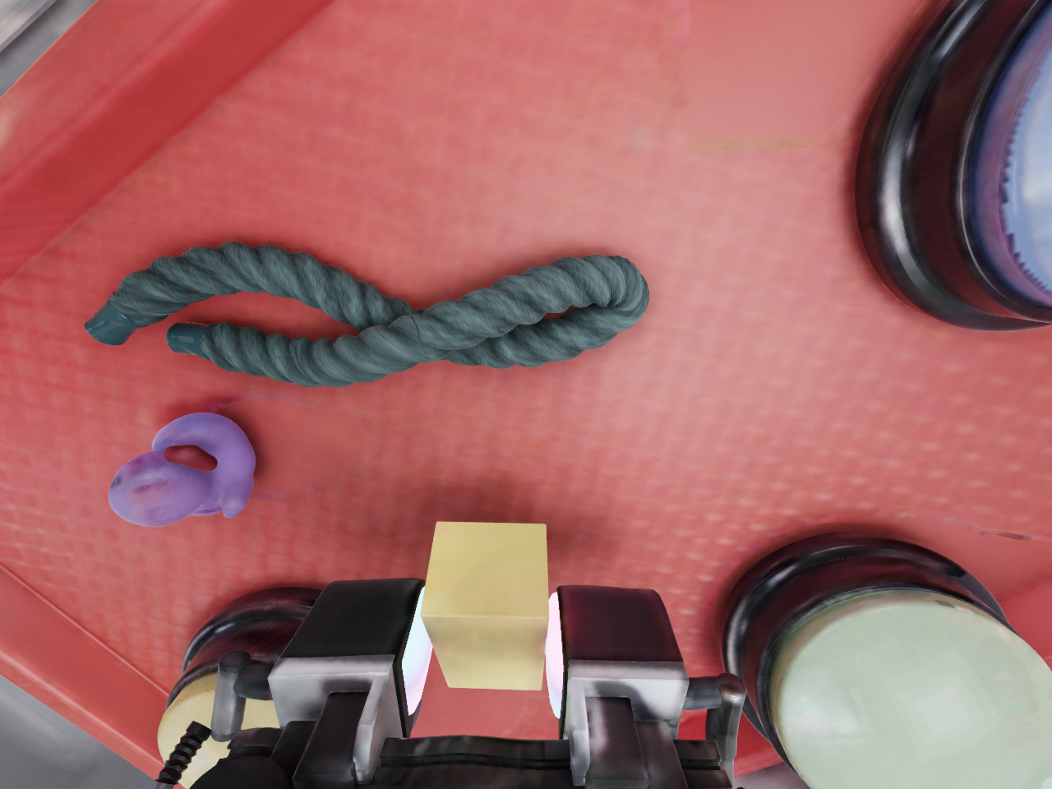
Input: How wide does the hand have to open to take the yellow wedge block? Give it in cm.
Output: 3.1
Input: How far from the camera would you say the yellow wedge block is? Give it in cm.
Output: 11.4
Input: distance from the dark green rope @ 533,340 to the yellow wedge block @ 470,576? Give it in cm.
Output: 6.3
